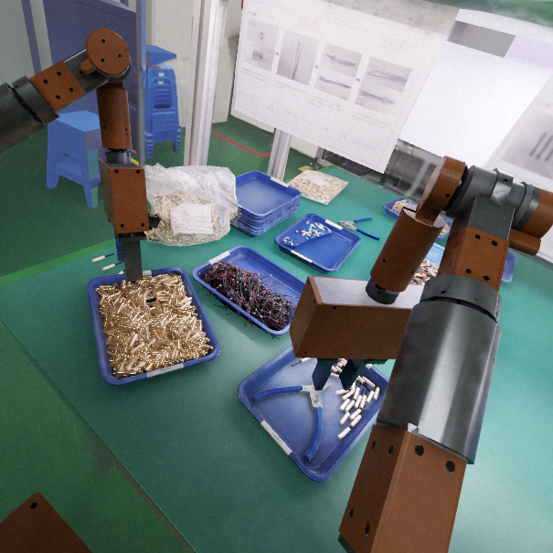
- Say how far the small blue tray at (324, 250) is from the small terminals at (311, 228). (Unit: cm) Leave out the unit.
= 8.8
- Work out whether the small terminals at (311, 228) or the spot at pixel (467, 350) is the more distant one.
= small terminals at (311, 228)
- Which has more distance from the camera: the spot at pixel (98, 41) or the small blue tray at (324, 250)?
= small blue tray at (324, 250)
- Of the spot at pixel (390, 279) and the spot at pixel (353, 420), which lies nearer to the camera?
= spot at pixel (390, 279)
